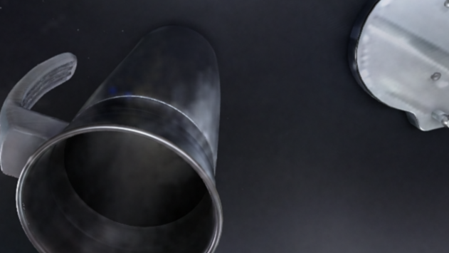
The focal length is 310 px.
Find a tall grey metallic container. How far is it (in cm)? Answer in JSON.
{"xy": [117, 158], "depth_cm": 22.4}
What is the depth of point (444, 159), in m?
0.350
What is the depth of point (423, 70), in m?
0.297
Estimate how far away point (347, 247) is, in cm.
40.7
